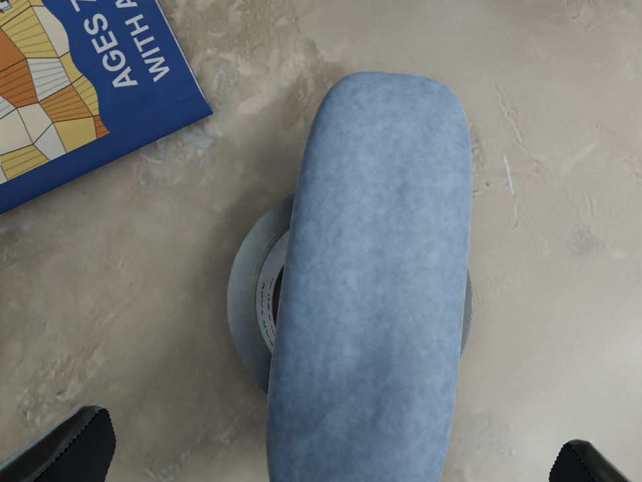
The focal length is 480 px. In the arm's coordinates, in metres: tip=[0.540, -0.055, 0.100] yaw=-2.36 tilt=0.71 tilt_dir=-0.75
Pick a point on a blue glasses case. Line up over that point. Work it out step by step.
Blue glasses case: at (345, 402)
Going straight down, the gripper lands at: (338, 404)
Error right in the image ≈ 0.002 m
Error up in the image ≈ 0.001 m
Image right, in the arm's axes = (cos(yaw), sin(yaw)) = (cos(-2.36), sin(-2.36)) = (-0.710, -0.704)
Image up, in the arm's axes = (-sin(yaw), cos(yaw)) = (0.704, -0.710)
Move = error right * image right + error up * image up = 0.002 * (-0.710, -0.704) + 0.001 * (0.704, -0.710) = (-0.001, -0.002) m
New position = tip + move = (0.540, -0.055) + (-0.001, -0.002) = (0.539, -0.057) m
Length of the move = sqrt((-0.001)^2 + (-0.002)^2) = 0.002 m
Lined up before moving (within 0.02 m)? 0.002 < 0.02, so yes
